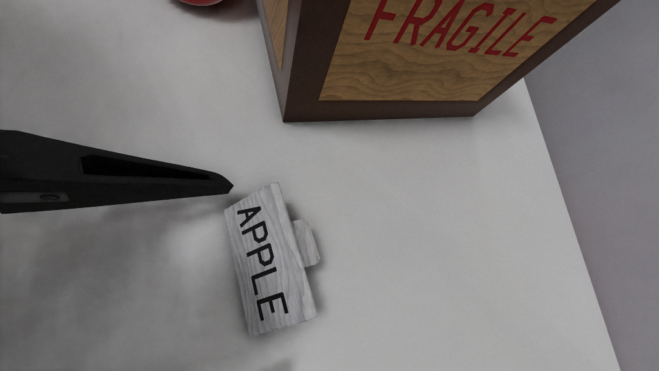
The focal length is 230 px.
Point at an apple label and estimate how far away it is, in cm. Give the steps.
Position in the image: (277, 296)
Edge pixels: (262, 188), (290, 325)
Span in the image = sqrt((290 - 262)^2 + (325 - 188)^2) = 140 px
True span ≈ 6.6 cm
Depth = focal length * true span / span in the image = 230 * 6.6 / 140 = 10.8 cm
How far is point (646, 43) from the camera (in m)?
0.205
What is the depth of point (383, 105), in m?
0.181
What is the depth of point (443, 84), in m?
0.175
